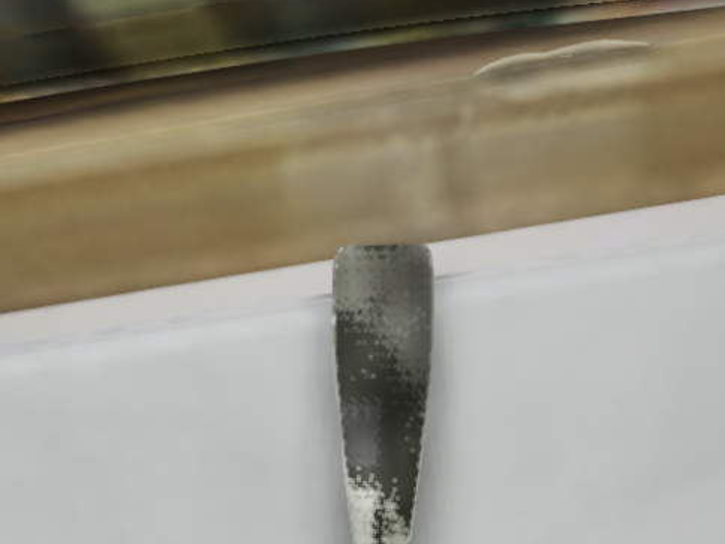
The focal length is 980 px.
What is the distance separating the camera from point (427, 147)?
19.0 centimetres

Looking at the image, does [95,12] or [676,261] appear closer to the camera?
[676,261]

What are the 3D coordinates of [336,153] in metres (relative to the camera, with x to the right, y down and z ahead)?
(-0.005, -0.023, 0.191)

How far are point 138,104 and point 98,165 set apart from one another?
1.63 inches

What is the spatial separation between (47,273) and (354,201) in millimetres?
64

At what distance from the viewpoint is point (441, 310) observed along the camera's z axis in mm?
164

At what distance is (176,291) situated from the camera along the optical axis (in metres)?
0.19

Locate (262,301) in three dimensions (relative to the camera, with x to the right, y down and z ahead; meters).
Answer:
(-0.017, 0.005, 0.172)

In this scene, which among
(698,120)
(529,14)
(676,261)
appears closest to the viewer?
(676,261)

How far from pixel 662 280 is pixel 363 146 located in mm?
62

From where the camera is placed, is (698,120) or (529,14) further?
(529,14)

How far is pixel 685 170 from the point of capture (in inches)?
7.58

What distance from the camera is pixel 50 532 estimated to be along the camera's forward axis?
180mm

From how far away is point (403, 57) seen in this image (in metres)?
0.23

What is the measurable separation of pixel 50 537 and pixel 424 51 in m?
0.13

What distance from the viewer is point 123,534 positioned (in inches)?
7.11

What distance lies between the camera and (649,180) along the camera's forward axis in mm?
193

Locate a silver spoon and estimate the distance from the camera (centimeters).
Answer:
(379, 496), 16.8 centimeters
